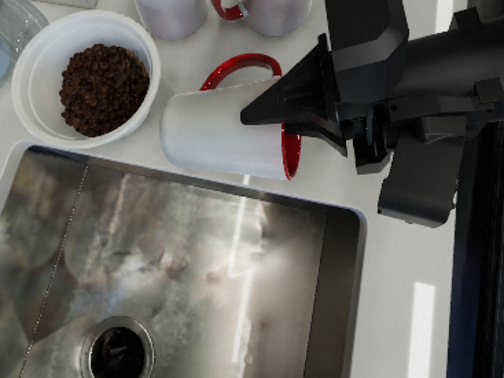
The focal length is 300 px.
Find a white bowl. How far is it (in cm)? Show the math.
Location: (63, 35)
Edges: (12, 79), (158, 79)
Span in pixels = 158 - 12 = 146 px
Real span ≈ 15.5 cm
Depth = focal length × real span / span in pixels = 300 × 15.5 / 146 = 31.8 cm
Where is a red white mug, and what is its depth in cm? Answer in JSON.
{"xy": [202, 117], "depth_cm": 24.6}
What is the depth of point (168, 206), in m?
0.496
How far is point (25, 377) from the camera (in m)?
0.453
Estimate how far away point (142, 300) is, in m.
0.473
